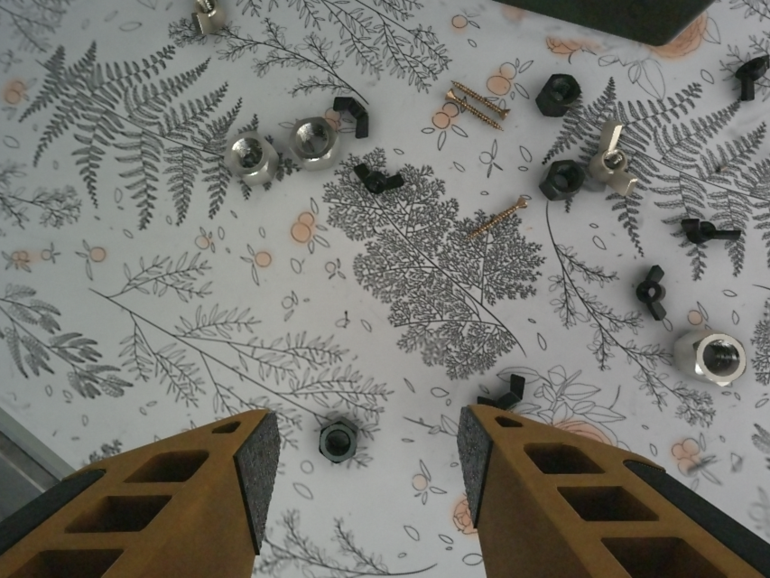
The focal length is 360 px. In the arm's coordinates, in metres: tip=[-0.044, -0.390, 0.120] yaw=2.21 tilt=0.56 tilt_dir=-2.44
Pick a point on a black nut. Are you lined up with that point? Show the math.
Black nut: pixel (325, 433)
Where the gripper would land: (376, 375)
Gap right in the picture ≈ -0.024 m
Gap up in the picture ≈ -0.026 m
Picture right, in the arm's axes = (cos(yaw), sin(yaw)) = (cos(2.21), sin(2.21)) = (-0.597, 0.803)
Picture up, in the arm's axes = (-sin(yaw), cos(yaw)) = (-0.803, -0.597)
Move = gap right × picture right + gap up × picture up = -0.024 × (-0.597, 0.803) + (-0.026) × (-0.803, -0.597) = (0.035, -0.004) m
New position = tip + move = (-0.044, -0.390) + (0.035, -0.004) = (-0.009, -0.394) m
Length of the move = √(0.035² + (-0.004)²) = 0.035 m
Lined up (within 0.02 m)? 0.035 ≥ 0.02, so no
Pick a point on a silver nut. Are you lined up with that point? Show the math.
Silver nut: pixel (319, 127)
Where the gripper would land: (376, 375)
Gap right in the picture ≈ -0.029 m
Gap up in the picture ≈ 0.125 m
Picture right, in the arm's axes = (cos(yaw), sin(yaw)) = (cos(2.21), sin(2.21)) = (-0.597, 0.803)
Picture up, in the arm's axes = (-sin(yaw), cos(yaw)) = (-0.803, -0.597)
Move = gap right × picture right + gap up × picture up = -0.029 × (-0.597, 0.803) + 0.125 × (-0.803, -0.597) = (-0.083, -0.098) m
New position = tip + move = (-0.044, -0.390) + (-0.083, -0.098) = (-0.127, -0.488) m
Length of the move = √((-0.083)² + (-0.098)²) = 0.128 m
Lined up (within 0.02 m)? 0.128 ≥ 0.02, so no
